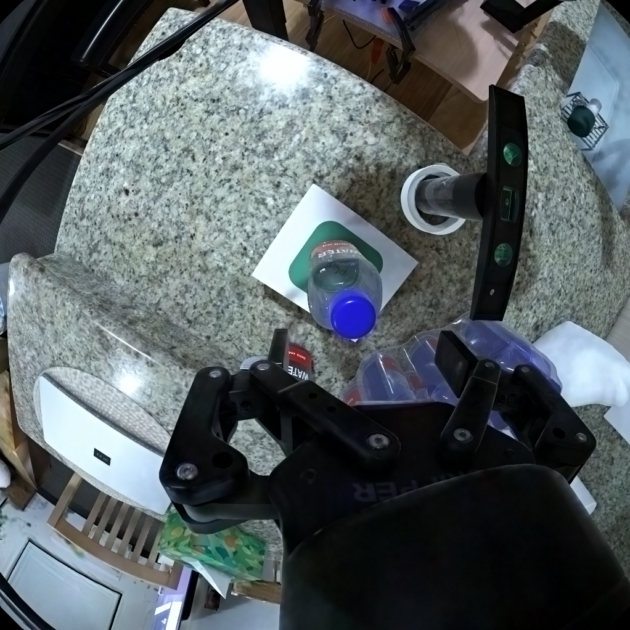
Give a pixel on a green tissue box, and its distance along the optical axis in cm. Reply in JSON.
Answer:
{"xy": [227, 553], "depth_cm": 42.6}

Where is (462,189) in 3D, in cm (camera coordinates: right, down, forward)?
(14.3, -12.2, 24.4)

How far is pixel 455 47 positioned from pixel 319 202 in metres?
0.407

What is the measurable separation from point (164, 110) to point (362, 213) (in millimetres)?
343

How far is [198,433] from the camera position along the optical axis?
0.254 ft

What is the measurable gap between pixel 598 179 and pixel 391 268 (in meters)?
0.522

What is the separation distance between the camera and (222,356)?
460 millimetres

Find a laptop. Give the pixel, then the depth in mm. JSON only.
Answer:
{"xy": [84, 426], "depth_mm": 377}

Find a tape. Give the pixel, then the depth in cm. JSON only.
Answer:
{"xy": [412, 189], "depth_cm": 35.5}

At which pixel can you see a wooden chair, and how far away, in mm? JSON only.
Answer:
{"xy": [68, 532], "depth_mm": 507}

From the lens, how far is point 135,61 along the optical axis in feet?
0.217

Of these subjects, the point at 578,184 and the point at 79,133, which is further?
the point at 79,133

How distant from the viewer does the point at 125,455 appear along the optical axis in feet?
1.306

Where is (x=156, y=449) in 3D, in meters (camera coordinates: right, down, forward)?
(-0.259, 0.219, 0.399)

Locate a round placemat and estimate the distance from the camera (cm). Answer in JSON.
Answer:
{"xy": [124, 409], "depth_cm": 37.5}

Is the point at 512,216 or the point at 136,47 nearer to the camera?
the point at 512,216

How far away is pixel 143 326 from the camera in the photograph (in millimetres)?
399

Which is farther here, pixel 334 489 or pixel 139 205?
pixel 139 205

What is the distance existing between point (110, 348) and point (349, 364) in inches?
14.66

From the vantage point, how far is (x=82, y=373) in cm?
35.2

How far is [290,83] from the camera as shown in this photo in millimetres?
324

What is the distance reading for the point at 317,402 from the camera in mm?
88
